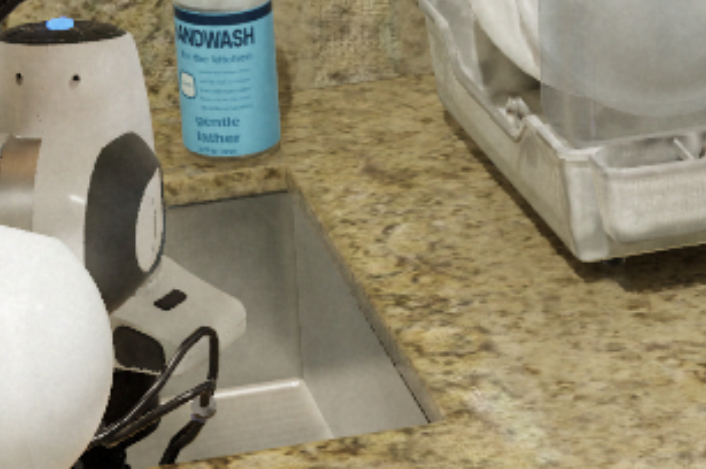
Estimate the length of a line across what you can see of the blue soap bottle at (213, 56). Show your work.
True span ≈ 6.2 cm
Edge pixels: (177, 59), (275, 52)
Span in the image = √((275 − 177)² + (59 − 52)²) = 98 px
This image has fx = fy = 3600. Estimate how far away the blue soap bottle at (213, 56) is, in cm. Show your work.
Depth = focal length × true span / span in the image = 3600 × 6.2 / 98 = 227.8 cm
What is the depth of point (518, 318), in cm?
204.7
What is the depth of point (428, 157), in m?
2.28
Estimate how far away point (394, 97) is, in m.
2.39
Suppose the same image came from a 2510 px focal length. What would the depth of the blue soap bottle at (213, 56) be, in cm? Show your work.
Depth = focal length × true span / span in the image = 2510 × 6.2 / 98 = 158.8 cm
